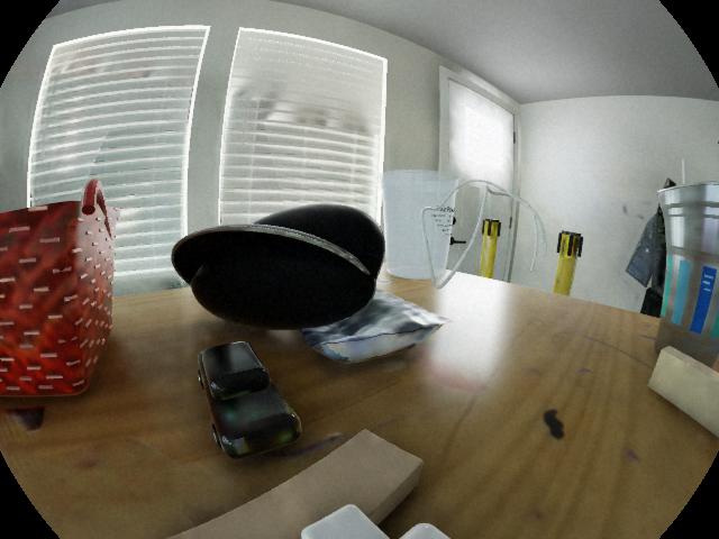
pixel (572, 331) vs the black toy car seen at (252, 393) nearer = The black toy car seen at (252, 393).
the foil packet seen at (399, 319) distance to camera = 15.7 cm.
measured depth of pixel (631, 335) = 15.6 cm.
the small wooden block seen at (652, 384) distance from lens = 8.7 cm.
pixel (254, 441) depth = 7.6 cm.
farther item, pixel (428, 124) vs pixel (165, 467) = Pixel (428, 124).
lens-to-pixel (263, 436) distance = 7.8 cm.
